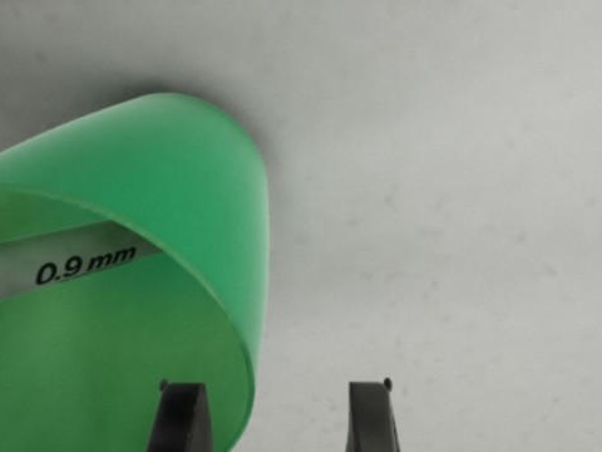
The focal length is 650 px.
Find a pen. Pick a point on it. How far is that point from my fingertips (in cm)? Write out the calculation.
Where the fingertips would meet: pixel (277, 425), depth ≈ 11.9 cm
Pen: pixel (108, 237), depth ≈ 14.6 cm
Ahead = object depth - fingertip depth = 14.6 - 11.9 = 2.7 cm
Right of the fingertips ≈ -4.0 cm
Down from the fingertips ≈ -3.4 cm
Distance = sqrt(ahead^2 + right^2 + down^2) = sqrt(2.7^2 + (-4.0)^2 + (-3.4)^2) = 5.9 cm
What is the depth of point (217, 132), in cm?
15.9
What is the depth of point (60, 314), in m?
0.17
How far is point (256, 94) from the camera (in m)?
0.18
